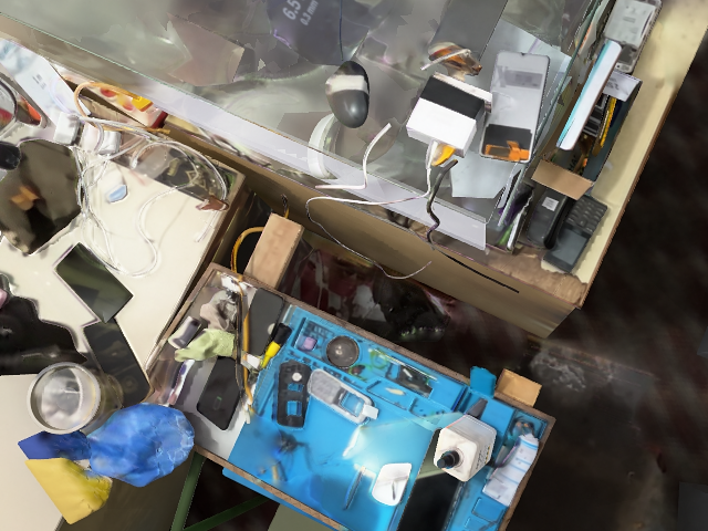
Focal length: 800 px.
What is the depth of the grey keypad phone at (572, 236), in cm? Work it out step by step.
Real size: about 13.6 cm
Edges: (555, 267), (594, 198)
Apparent size = sqrt((594 - 555)^2 + (267 - 198)^2) = 79 px
Distance from the camera = focal length * real size / apparent size = 800 * 13.6 / 79 = 137.7 cm
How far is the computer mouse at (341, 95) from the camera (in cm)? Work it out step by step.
Real size: about 6.8 cm
Edges: (326, 95), (370, 95)
Apparent size = 370 - 326 = 44 px
Distance from the camera = focal length * real size / apparent size = 800 * 6.8 / 44 = 123.6 cm
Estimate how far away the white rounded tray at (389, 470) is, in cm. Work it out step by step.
Real size: about 7.2 cm
Edges: (384, 503), (397, 463)
Apparent size = sqrt((397 - 384)^2 + (503 - 463)^2) = 42 px
Distance from the camera = focal length * real size / apparent size = 800 * 7.2 / 42 = 137.1 cm
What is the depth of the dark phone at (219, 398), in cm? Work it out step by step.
Real size: about 11.7 cm
Edges: (210, 421), (235, 361)
Apparent size = sqrt((235 - 210)^2 + (421 - 361)^2) = 65 px
Distance from the camera = focal length * real size / apparent size = 800 * 11.7 / 65 = 144.0 cm
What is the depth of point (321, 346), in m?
1.430
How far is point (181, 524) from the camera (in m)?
1.469
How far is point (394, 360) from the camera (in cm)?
138.6
